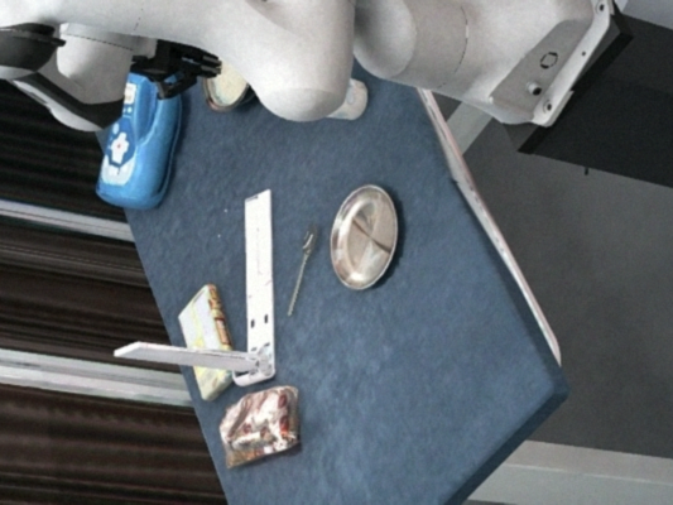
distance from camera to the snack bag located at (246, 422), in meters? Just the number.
2.77
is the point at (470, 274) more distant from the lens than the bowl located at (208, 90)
nope
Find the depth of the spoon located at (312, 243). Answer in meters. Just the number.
2.78
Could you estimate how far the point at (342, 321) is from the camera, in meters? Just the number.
2.70
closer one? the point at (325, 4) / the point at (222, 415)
point at (325, 4)
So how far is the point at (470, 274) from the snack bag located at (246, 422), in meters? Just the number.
0.43
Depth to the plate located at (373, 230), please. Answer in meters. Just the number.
2.68
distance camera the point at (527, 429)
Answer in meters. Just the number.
2.42
